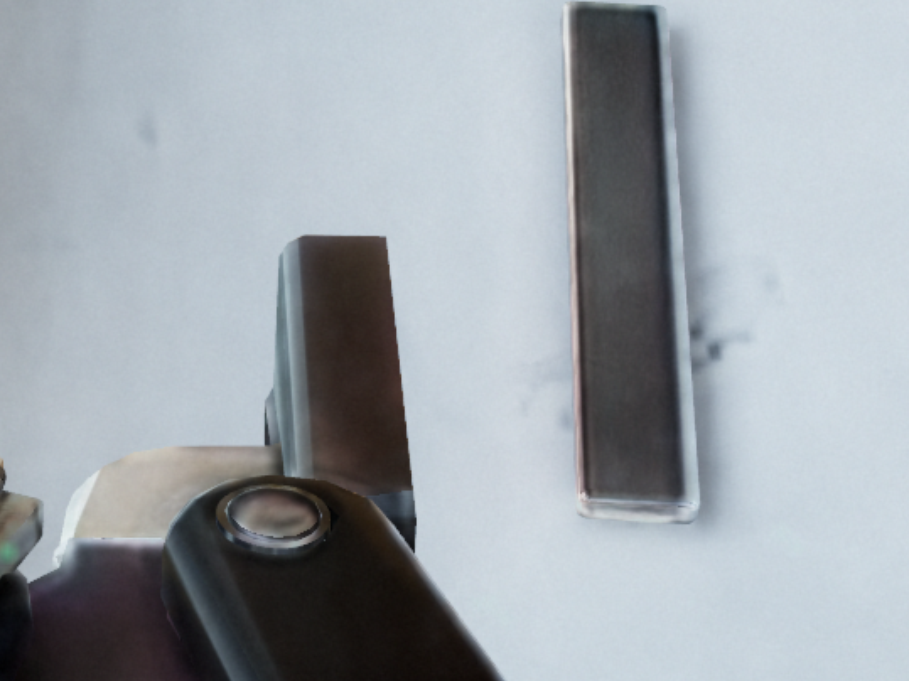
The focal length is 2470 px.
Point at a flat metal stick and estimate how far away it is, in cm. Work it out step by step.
Pixel: (651, 479)
Edge pixels: (568, 264), (684, 260)
Span in the image = √((684 − 568)² + (264 − 260)²) = 116 px
True span ≈ 1.1 cm
Depth = focal length × true span ÷ span in the image = 2470 × 1.1 ÷ 116 = 23.4 cm
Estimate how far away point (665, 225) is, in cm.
23.3
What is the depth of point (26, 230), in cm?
23.7
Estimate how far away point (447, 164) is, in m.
0.242
